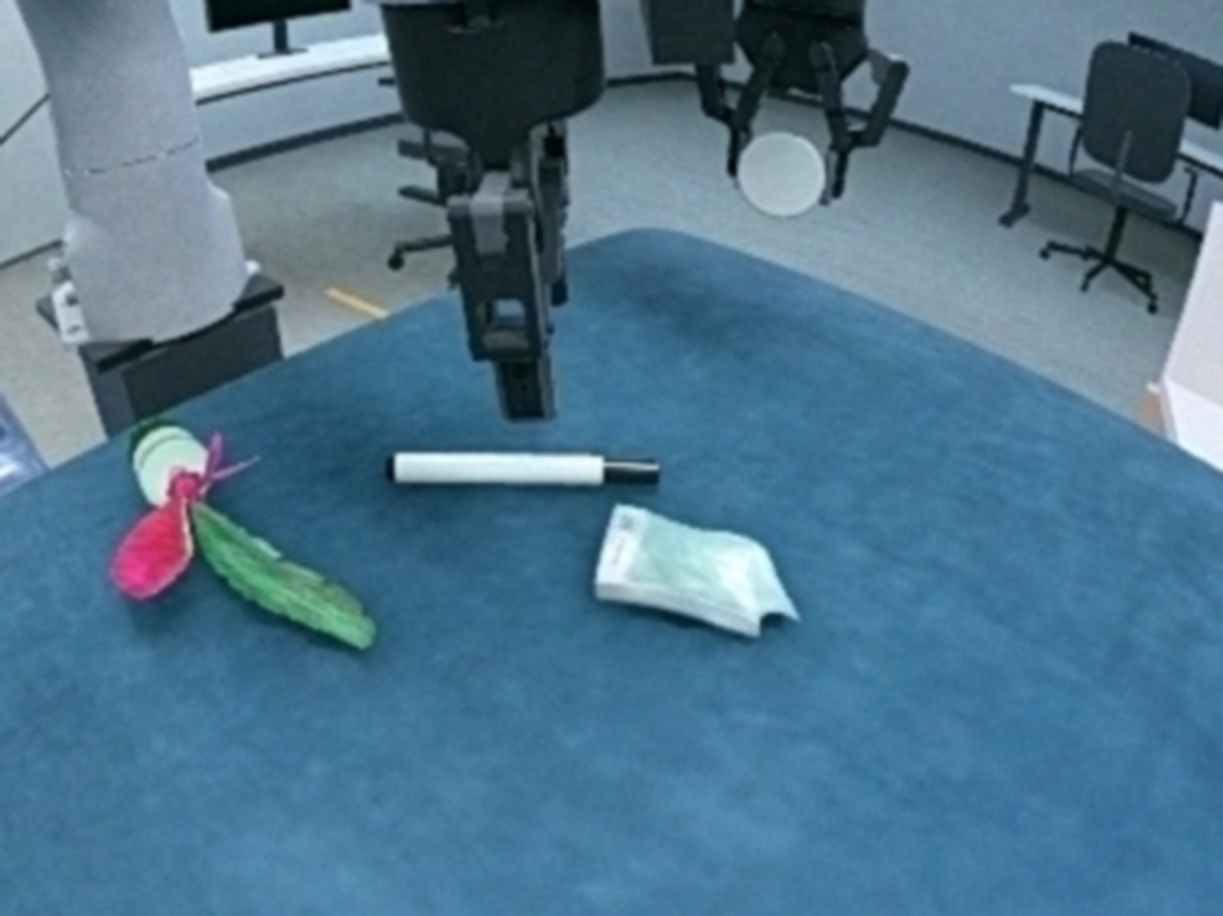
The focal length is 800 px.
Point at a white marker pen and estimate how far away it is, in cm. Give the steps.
Position in the image: (415, 464)
Edges: (385, 466), (603, 470)
Span in pixels = sqrt((603 - 385)^2 + (470 - 466)^2) = 218 px
Real span ≈ 11.4 cm
Distance = focal length * real span / span in pixels = 800 * 11.4 / 218 = 41.8 cm
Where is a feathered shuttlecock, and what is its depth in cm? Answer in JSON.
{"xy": [301, 594], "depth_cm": 33.8}
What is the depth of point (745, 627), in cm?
33.0
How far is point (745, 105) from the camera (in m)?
0.42
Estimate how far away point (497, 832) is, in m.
0.27
